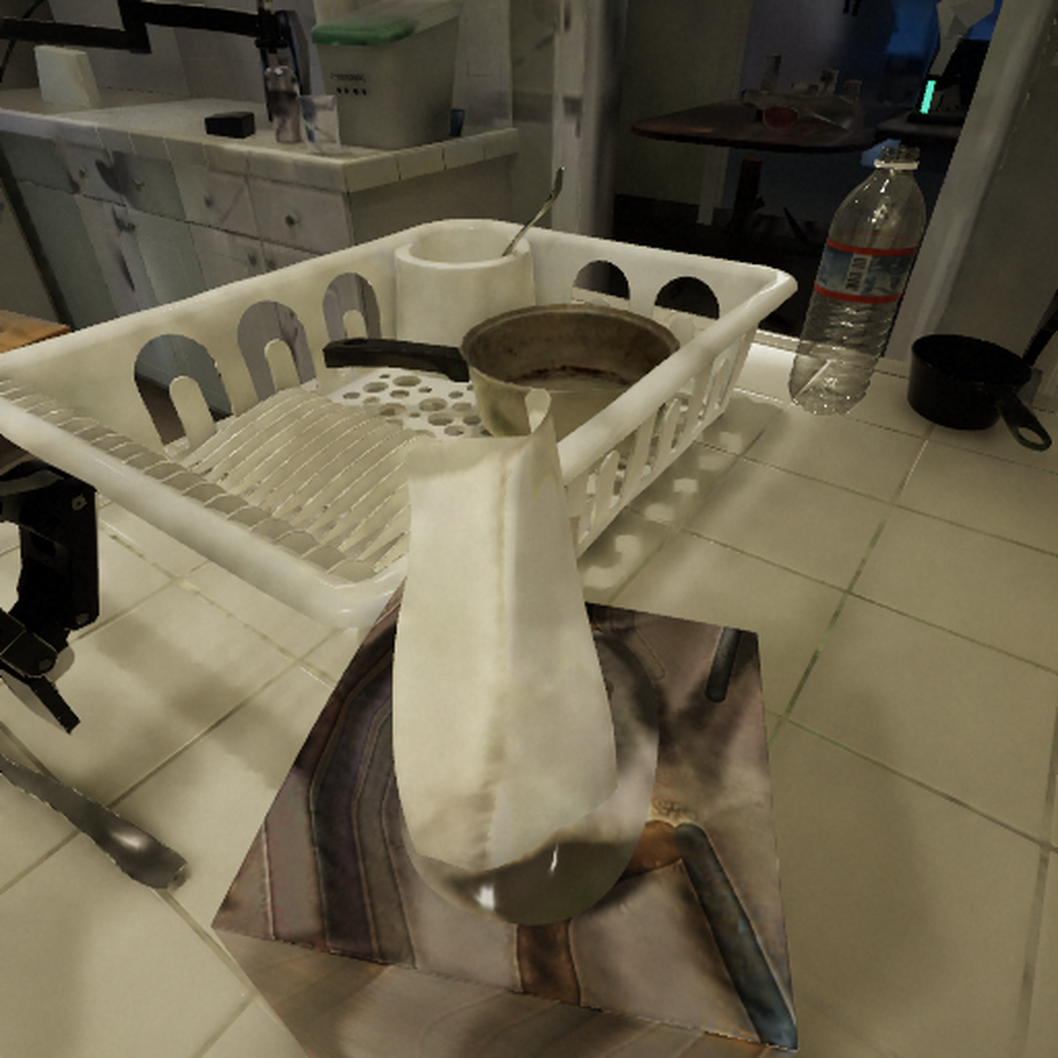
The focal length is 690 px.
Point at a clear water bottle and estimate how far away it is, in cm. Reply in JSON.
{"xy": [883, 205], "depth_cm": 48.5}
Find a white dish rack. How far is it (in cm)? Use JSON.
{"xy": [58, 399], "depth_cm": 42.4}
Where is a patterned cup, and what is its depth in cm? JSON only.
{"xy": [313, 125], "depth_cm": 149.9}
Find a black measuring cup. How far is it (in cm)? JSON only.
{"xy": [966, 401], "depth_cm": 53.7}
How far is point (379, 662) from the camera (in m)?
0.195
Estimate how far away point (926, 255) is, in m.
1.431
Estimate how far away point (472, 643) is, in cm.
13.7
